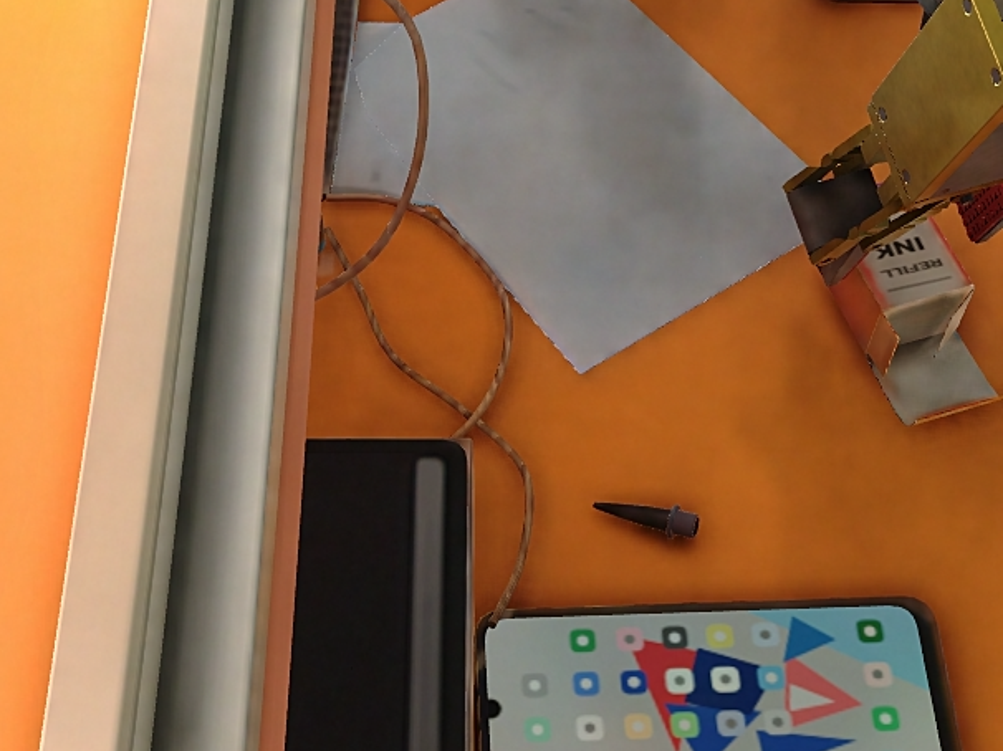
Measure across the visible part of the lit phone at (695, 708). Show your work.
True size ≈ 17.3 cm
Edges: (476, 716), (953, 700)
Size in pixels = √((953 - 476)² + (716 - 700)²) = 477 px
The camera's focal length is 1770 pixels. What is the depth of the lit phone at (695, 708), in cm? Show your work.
Distance = focal length × true size / size in pixels = 1770 × 17.3 / 477 = 64.2 cm
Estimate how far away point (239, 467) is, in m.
0.358
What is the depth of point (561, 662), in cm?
65.8
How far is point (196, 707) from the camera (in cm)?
33.1
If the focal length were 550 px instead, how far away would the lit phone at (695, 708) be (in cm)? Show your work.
Distance = focal length × true size / size in pixels = 550 × 17.3 / 477 = 19.9 cm
